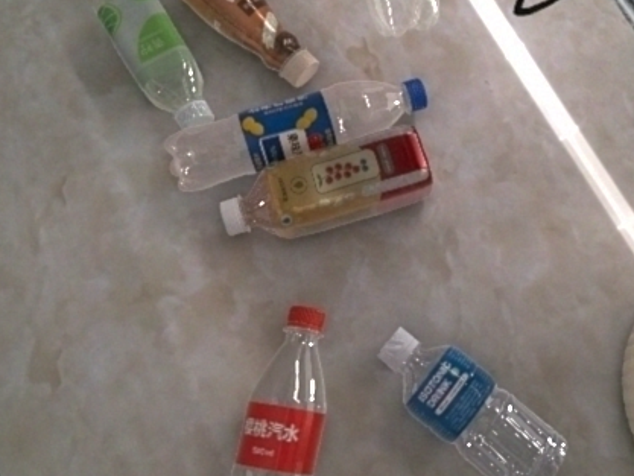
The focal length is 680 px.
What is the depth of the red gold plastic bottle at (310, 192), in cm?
58.0
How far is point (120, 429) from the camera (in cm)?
55.6
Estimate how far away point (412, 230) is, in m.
0.633
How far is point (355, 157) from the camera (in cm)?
58.4
